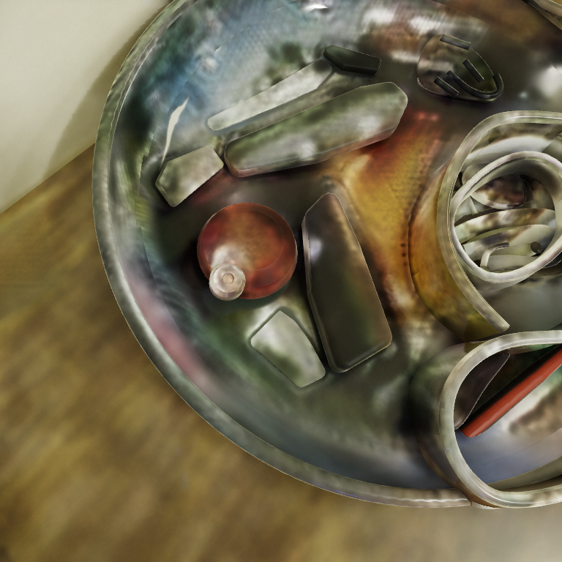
the pale angular block seen at (193,174) camera range: 217 mm.
the small four-sided chunk seen at (292,363) camera range: 205 mm.
the point at (267,110) camera range: 243 mm.
the long grey-green block seen at (326,128) camera range: 234 mm.
the dark angular block seen at (347,287) camera range: 209 mm.
